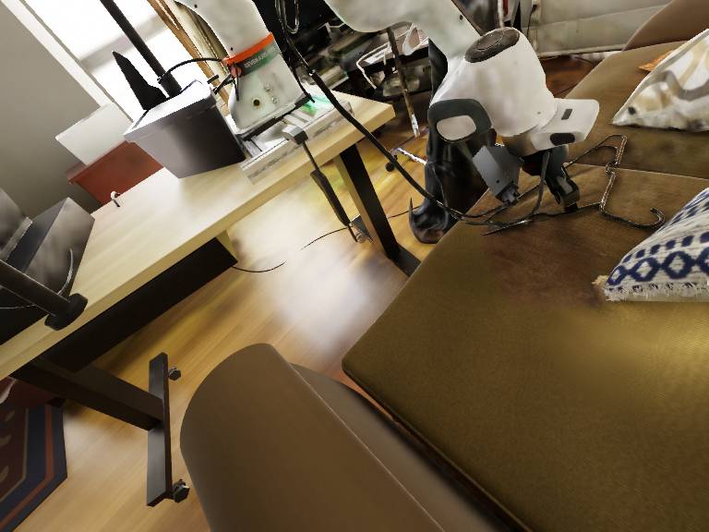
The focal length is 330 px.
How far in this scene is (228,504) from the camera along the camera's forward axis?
0.36 metres

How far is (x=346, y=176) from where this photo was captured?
1.07 meters

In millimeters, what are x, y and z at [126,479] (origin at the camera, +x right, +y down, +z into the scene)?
(-874, 817, 1263)

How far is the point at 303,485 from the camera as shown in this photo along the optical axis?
0.33 meters

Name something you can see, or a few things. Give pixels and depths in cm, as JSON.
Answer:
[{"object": "black clothes hanger", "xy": [618, 141], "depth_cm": 74.1}]

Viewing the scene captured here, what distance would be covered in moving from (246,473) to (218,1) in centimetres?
85.9

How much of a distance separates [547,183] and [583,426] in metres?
0.39

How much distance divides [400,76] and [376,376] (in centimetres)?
154.4

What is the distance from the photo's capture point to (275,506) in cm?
32.7

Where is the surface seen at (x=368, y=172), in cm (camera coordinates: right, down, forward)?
(8.7, -57.0, 201.2)

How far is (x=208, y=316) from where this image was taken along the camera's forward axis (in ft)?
5.61

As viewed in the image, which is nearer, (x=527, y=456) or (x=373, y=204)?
(x=527, y=456)

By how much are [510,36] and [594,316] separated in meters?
0.42

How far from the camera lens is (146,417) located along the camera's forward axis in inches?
45.48

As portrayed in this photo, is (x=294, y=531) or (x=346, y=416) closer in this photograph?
(x=294, y=531)

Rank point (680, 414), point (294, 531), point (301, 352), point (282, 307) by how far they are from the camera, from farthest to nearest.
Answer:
1. point (282, 307)
2. point (301, 352)
3. point (680, 414)
4. point (294, 531)

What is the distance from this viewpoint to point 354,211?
1.80 meters

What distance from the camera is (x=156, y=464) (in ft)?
3.57
